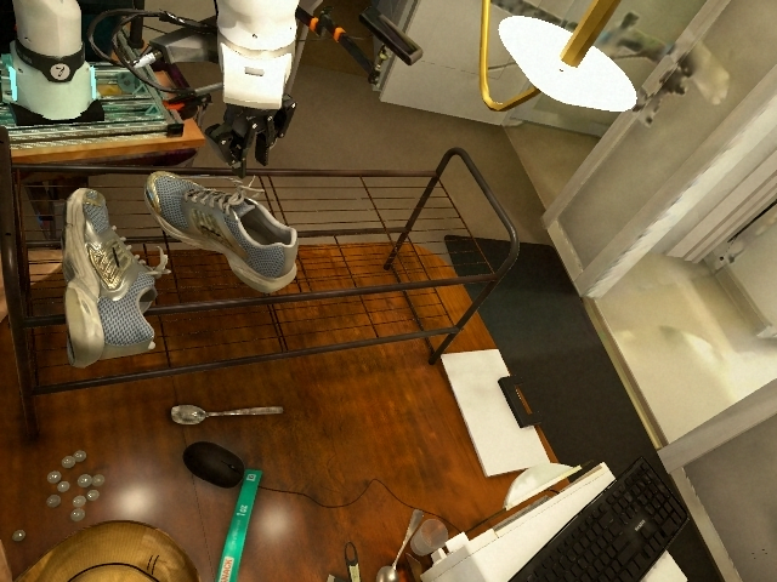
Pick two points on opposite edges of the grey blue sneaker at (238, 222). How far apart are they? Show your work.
Physical size ≈ 25.9 cm
Edge pixels: (158, 171), (295, 259)
Size in the image = sqrt((295 - 158)^2 + (259 - 171)^2) = 163 px
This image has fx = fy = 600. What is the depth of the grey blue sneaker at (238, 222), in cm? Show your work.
Depth = focal length * physical size / size in the image = 600 * 25.9 / 163 = 95.3 cm
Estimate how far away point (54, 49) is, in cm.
113.8
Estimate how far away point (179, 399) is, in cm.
109.9
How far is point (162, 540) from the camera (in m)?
0.928
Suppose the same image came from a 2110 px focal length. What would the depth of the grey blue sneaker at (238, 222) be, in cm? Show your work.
Depth = focal length * physical size / size in the image = 2110 * 25.9 / 163 = 335.3 cm
